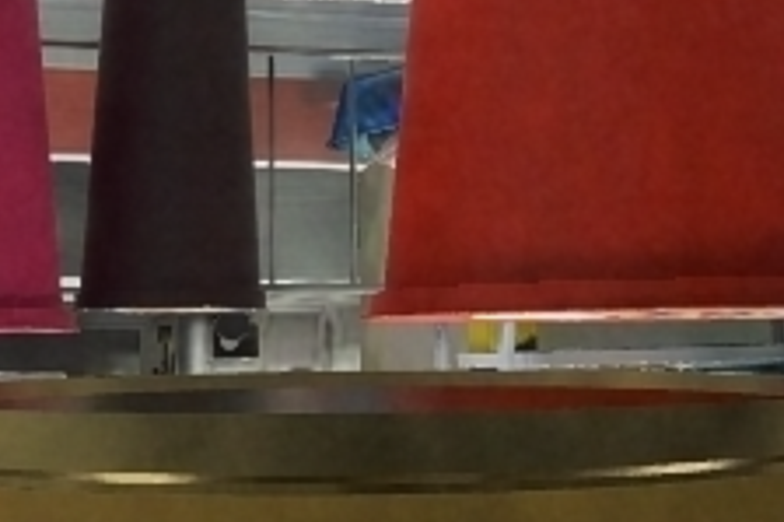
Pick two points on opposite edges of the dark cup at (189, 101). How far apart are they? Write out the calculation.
Physical size ≈ 4.1 cm
Opposite edges: (94, 101), (252, 101)
Size in the image = 252 - 94 = 158 px
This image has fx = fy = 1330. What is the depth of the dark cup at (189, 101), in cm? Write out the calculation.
Distance from the camera = focal length * physical size / size in the image = 1330 * 4.1 / 158 = 34.5 cm
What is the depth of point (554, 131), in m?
0.213
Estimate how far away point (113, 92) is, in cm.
34.6
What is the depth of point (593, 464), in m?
0.067
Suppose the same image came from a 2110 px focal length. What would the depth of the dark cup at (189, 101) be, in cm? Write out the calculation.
Distance from the camera = focal length * physical size / size in the image = 2110 * 4.1 / 158 = 54.8 cm
